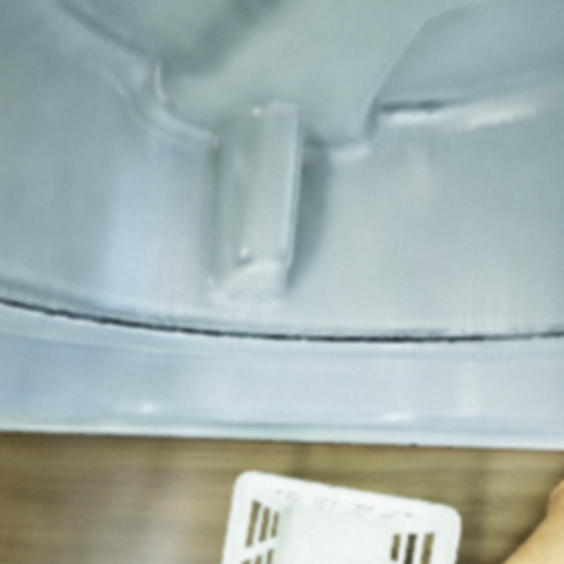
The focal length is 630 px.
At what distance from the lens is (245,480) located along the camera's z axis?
0.911ft

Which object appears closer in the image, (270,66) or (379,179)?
(270,66)

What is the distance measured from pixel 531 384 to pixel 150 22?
17.8cm

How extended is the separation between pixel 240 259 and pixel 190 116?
52mm

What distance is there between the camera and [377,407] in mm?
255

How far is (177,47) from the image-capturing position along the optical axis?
214 mm

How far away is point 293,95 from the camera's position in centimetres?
21.7

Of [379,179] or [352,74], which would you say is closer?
[352,74]

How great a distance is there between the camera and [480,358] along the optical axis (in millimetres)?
245

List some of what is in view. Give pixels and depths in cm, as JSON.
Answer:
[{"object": "white basket", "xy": [331, 537], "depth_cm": 32.0}]

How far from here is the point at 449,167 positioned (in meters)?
0.248

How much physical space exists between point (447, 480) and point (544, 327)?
0.133m

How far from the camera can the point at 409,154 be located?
252 millimetres

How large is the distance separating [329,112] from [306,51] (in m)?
0.035

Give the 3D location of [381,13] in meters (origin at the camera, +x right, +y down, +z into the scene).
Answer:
(0.024, -0.066, 0.180)

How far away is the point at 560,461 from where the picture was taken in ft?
1.062

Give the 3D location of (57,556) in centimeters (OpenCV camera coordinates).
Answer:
(-12.9, 15.8, 32.8)
